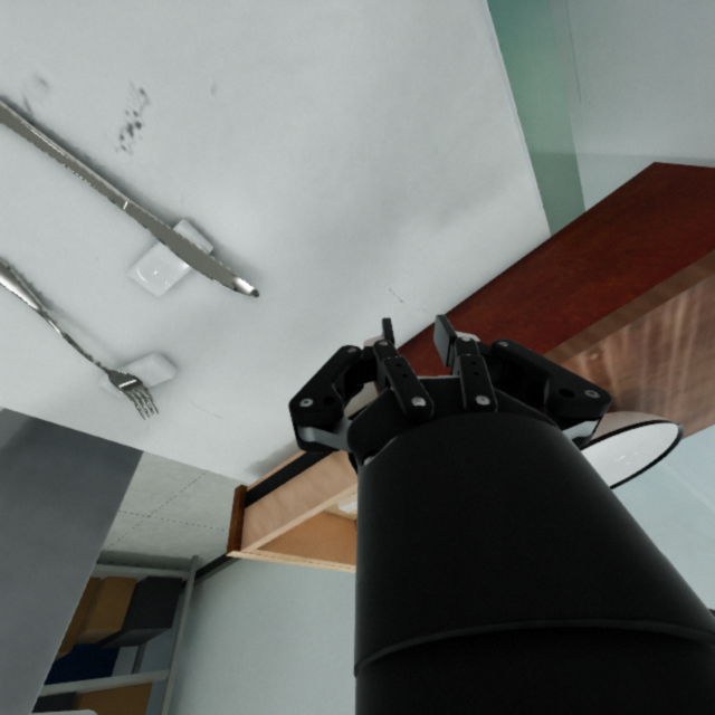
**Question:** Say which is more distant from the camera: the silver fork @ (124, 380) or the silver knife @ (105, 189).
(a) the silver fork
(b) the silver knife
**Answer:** a

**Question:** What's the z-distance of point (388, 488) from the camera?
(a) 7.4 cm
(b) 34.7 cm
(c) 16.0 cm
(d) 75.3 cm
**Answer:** a

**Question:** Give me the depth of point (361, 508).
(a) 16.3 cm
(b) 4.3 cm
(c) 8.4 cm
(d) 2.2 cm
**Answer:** c

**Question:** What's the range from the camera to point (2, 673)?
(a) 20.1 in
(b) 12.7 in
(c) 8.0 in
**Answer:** b

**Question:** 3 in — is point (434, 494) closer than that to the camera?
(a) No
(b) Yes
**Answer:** b

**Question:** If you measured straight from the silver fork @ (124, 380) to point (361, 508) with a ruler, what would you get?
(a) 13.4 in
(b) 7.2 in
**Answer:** a

